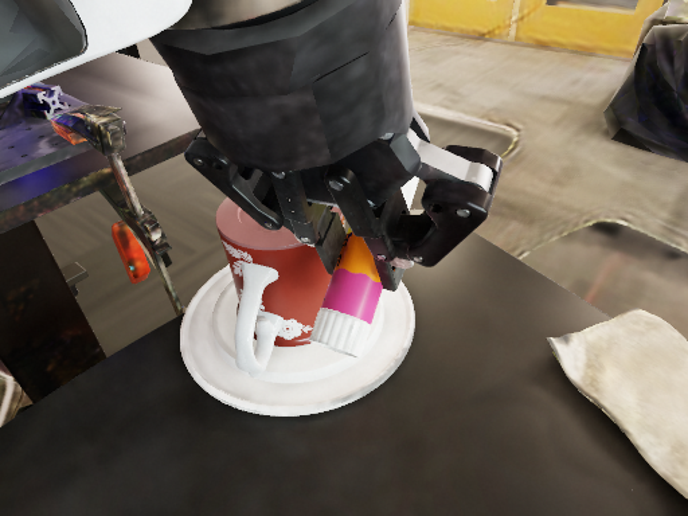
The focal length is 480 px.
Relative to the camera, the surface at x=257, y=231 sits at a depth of 32.0 cm.
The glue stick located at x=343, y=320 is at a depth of 25.1 cm.
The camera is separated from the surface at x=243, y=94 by 12.8 cm.
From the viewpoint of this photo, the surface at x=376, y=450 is 31.1 cm away.
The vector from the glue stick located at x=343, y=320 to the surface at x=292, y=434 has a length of 11.7 cm.
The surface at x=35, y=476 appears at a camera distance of 30.8 cm.
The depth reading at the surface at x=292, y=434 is 32.3 cm.
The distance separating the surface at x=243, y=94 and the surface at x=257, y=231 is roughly 19.7 cm.
